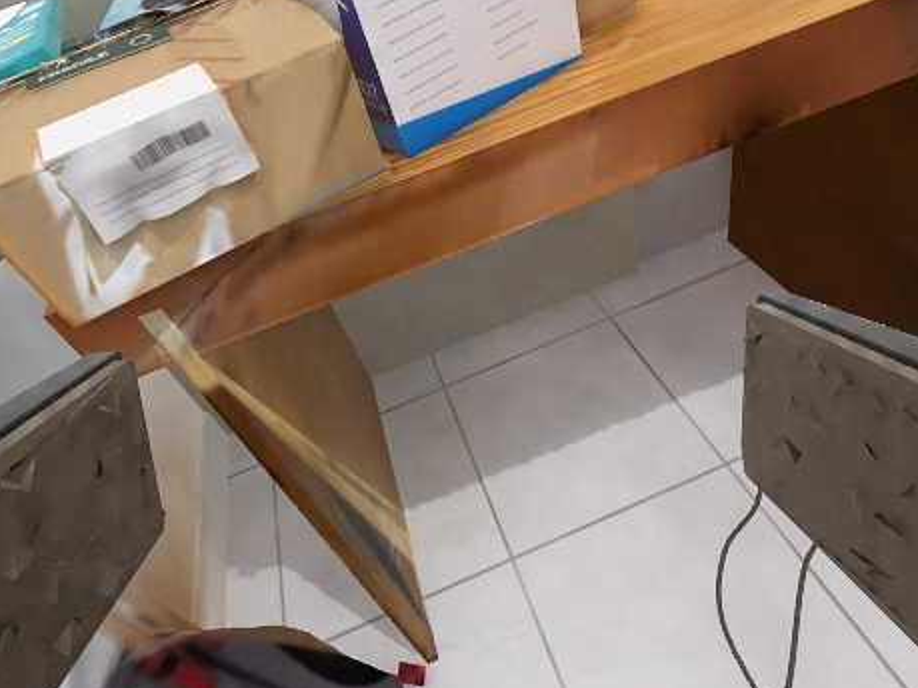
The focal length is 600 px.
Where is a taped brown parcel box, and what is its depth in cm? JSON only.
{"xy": [89, 183], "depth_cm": 34.3}
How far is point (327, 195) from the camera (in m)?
0.426
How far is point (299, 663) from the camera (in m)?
0.805
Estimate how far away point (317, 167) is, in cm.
41.1
